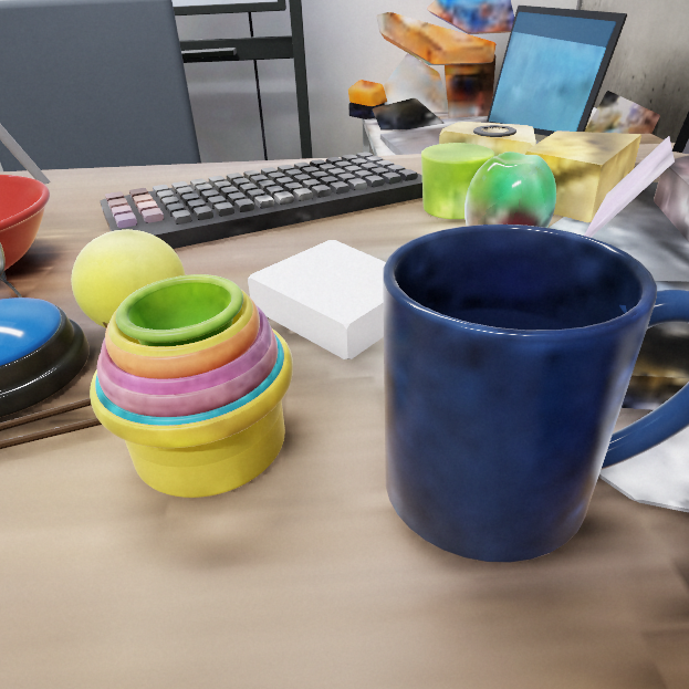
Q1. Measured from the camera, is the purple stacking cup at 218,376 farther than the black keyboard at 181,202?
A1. No

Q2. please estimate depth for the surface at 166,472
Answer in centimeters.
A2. 22.6 centimetres

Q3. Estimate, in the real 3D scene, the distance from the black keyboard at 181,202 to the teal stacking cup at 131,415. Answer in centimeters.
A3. 34.6 centimetres

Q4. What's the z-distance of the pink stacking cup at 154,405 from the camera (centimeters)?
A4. 20.3 centimetres

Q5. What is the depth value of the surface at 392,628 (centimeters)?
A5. 18.5 centimetres

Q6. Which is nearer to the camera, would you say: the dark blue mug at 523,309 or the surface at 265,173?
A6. The dark blue mug at 523,309

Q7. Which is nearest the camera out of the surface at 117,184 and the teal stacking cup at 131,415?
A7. The teal stacking cup at 131,415

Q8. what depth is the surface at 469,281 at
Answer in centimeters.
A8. 21.5 centimetres

